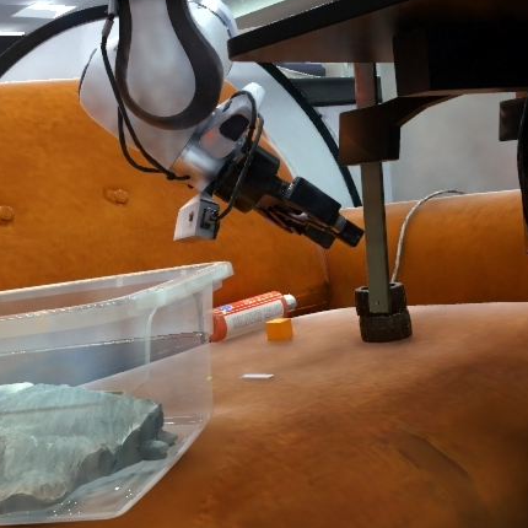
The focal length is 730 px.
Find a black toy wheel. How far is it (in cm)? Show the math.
Pixel: (381, 333)
Edges: (361, 331), (411, 323)
Size in the image = sqrt((411 - 361)^2 + (331 - 323)^2) = 51 px
Physical size: about 5.8 cm
Depth = focal length * physical size / size in the image = 730 * 5.8 / 51 = 83.0 cm
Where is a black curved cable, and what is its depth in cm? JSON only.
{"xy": [520, 135], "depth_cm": 68.9}
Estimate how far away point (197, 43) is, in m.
0.643
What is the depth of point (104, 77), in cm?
75.6
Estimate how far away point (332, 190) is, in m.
1.721
